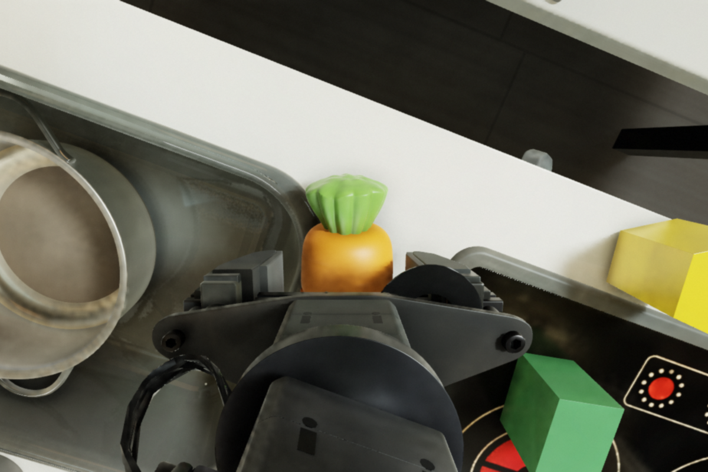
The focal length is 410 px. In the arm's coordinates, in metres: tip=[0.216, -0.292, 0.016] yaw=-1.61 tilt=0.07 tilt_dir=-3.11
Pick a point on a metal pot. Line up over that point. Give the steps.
Metal pot: pixel (57, 218)
Going straight down, the gripper lands at: (344, 268)
Error right in the image: about -0.167 m
Error up in the image: about 0.011 m
Image right, in the arm's axes = (cos(yaw), sin(yaw)) = (cos(-1.61), sin(-1.61)) = (-0.039, -0.999)
Image up, in the arm's axes = (-sin(yaw), cos(yaw)) = (0.999, -0.039)
Move = error right * image right + error up * image up = -0.167 * (-0.039, -0.999) + 0.011 * (0.999, -0.039) = (0.018, 0.166) m
Goal = tip + move = (0.216, -0.292) + (0.018, 0.166) = (0.234, -0.126) m
Distance to move = sqrt(0.018^2 + 0.166^2) = 0.167 m
Lined up already (within 0.02 m)? 0.167 >= 0.02, so no
